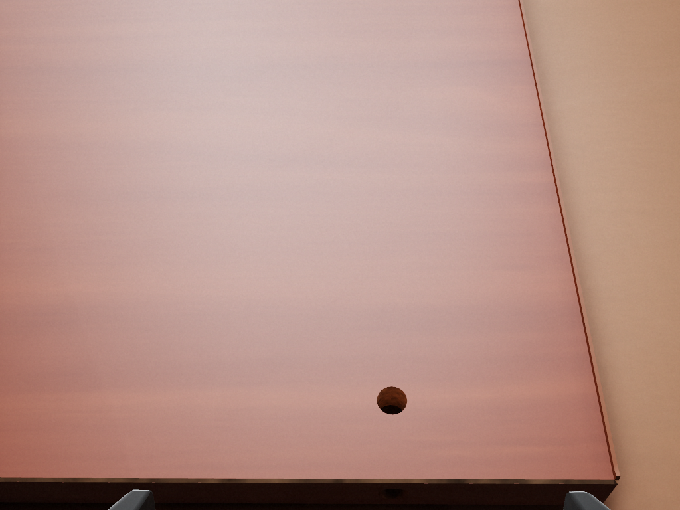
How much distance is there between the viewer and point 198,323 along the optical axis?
0.706ft

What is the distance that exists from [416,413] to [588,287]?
78 millimetres

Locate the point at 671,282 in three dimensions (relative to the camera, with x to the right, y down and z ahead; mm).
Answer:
(105, 9, 239)

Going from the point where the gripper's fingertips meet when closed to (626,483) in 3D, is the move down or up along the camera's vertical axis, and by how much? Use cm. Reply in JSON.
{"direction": "down", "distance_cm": 2.3}

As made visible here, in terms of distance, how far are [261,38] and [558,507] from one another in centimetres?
19.4

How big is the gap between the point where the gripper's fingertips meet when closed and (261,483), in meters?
0.086

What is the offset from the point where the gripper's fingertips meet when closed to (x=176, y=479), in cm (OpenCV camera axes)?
(-4.3, 1.7, 8.1)

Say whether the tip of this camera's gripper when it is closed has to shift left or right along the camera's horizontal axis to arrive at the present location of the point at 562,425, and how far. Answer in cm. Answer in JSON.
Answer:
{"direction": "right", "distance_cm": 5.4}

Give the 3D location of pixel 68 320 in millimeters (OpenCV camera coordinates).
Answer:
(-78, 19, 217)

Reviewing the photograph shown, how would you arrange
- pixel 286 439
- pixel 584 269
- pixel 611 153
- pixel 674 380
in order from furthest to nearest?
pixel 611 153 → pixel 584 269 → pixel 674 380 → pixel 286 439

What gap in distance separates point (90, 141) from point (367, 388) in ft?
0.434

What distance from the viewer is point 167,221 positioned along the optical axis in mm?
238

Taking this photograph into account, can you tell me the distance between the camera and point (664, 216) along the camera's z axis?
0.837 ft

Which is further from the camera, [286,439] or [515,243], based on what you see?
[515,243]

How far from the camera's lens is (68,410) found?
0.659 feet

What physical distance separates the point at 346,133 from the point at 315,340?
0.081 meters

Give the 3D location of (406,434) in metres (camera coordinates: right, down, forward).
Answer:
(0.017, 0.046, 0.194)

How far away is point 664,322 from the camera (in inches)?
9.10

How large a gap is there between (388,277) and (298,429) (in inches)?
2.10

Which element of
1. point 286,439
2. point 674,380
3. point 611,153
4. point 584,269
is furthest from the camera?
point 611,153

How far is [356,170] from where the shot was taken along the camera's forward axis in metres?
0.248

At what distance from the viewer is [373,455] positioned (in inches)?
7.51

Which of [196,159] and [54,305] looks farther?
[196,159]

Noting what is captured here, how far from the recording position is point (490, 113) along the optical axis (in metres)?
0.261

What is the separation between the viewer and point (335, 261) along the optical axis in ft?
0.742

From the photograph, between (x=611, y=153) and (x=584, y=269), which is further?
(x=611, y=153)

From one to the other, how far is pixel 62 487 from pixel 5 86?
0.156 m
